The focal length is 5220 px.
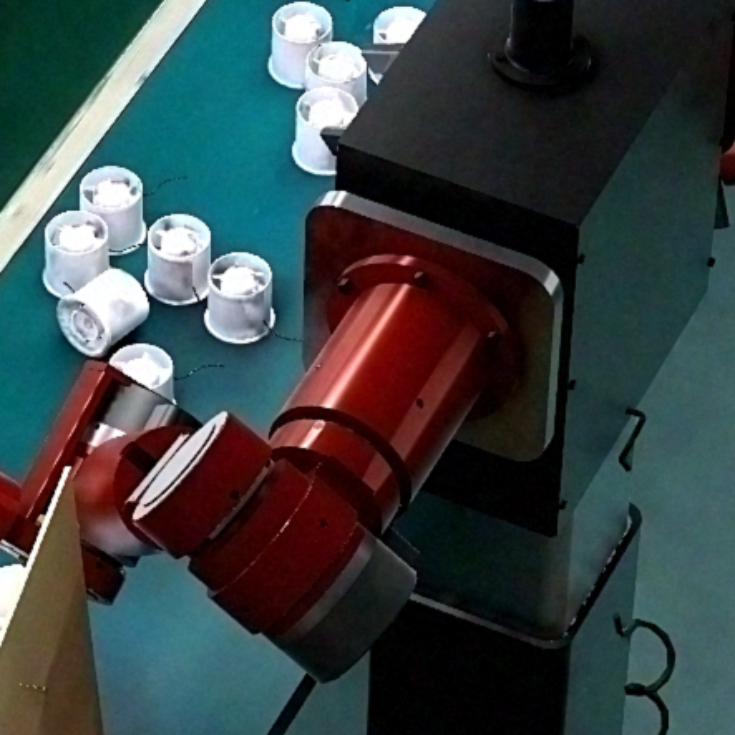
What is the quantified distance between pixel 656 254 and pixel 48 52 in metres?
0.886

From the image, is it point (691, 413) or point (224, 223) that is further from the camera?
point (691, 413)

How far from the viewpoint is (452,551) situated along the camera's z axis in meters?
3.915

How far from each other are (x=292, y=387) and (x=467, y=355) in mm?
656

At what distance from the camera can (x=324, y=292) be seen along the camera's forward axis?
3.616 m

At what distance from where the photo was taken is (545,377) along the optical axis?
3.574m

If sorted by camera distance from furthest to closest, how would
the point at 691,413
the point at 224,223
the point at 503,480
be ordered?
the point at 691,413
the point at 224,223
the point at 503,480

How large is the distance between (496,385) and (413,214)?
0.131 metres

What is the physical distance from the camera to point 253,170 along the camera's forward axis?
4361mm

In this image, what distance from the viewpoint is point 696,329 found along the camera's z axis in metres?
5.266

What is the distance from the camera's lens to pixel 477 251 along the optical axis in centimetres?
352.4

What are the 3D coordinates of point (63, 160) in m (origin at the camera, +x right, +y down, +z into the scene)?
(-0.254, -0.173, 4.364)

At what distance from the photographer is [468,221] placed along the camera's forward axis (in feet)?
11.687

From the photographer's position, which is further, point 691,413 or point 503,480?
point 691,413

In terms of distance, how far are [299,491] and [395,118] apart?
306 millimetres

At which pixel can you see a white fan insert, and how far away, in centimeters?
(246,311), 419.8 centimeters

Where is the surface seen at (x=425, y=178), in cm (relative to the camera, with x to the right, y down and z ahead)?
(3.9, -12.9, 355.2)

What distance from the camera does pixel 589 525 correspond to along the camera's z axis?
3.904 meters
